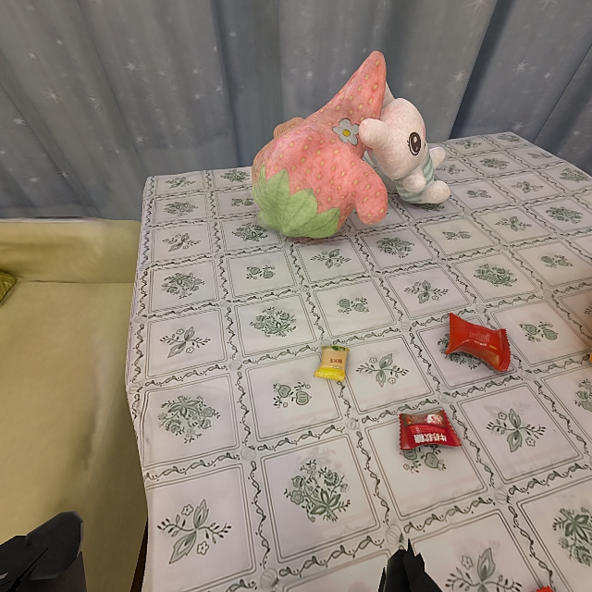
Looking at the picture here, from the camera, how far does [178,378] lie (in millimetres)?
317

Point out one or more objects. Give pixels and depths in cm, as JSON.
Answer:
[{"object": "white plush rabbit", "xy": [407, 155], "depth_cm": 42.5}, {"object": "yellow wrapped candy", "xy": [328, 364], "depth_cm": 32.7}, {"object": "red milk candy", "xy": [415, 433], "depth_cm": 27.9}, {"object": "red snack pack", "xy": [462, 337], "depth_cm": 32.9}]

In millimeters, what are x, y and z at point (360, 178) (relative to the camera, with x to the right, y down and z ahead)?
(78, -143, 375)

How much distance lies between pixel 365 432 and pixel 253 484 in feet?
0.365

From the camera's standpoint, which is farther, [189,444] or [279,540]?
[189,444]

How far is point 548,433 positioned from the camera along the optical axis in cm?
29.4

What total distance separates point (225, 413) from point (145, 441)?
0.073 metres

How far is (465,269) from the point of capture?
420mm

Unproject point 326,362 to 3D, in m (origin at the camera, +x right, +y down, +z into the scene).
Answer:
(0.033, 0.071, 0.329)

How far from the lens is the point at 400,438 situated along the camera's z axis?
0.285 meters

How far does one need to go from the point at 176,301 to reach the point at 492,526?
14.99 inches

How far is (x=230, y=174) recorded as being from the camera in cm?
58.3

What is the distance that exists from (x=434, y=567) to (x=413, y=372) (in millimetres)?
160

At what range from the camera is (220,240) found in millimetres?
458

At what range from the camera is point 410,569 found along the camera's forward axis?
0.081m

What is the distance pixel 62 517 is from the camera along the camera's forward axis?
77 millimetres

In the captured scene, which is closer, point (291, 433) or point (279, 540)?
point (279, 540)

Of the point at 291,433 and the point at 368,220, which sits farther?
the point at 368,220
